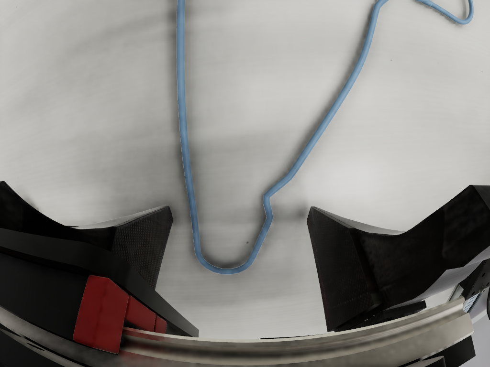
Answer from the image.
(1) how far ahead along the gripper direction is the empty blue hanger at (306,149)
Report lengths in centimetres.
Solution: 1.6
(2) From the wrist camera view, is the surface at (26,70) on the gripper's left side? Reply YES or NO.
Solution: YES
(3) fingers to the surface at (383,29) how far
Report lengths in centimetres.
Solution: 14.6
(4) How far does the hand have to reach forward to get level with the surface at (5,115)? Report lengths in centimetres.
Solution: 3.2
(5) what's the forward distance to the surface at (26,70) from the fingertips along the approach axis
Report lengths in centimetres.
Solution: 4.4
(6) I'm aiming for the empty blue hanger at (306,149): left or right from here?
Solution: right
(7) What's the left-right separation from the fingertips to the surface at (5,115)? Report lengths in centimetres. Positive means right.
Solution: -19.0
